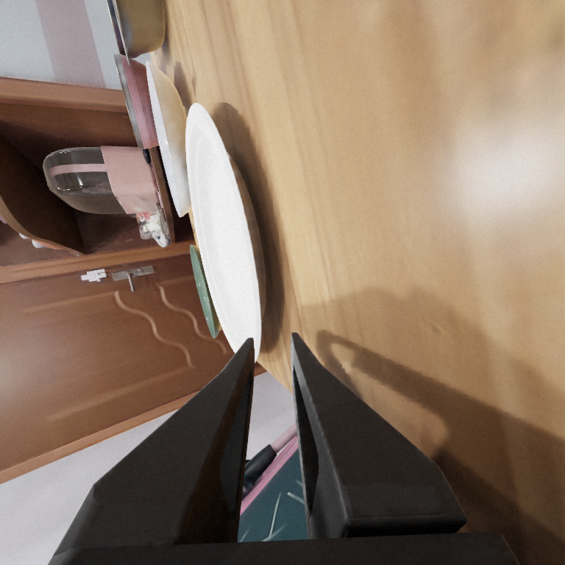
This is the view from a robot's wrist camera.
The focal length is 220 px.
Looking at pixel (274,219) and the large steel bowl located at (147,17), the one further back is the large steel bowl located at (147,17).
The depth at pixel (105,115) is 72.0 centimeters.
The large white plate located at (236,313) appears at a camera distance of 27.9 centimeters.
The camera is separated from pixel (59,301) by 111.9 centimeters.
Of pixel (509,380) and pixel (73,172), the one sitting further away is pixel (73,172).
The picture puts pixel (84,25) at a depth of 68.2 centimeters.
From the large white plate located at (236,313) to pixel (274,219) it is 17.4 centimeters.
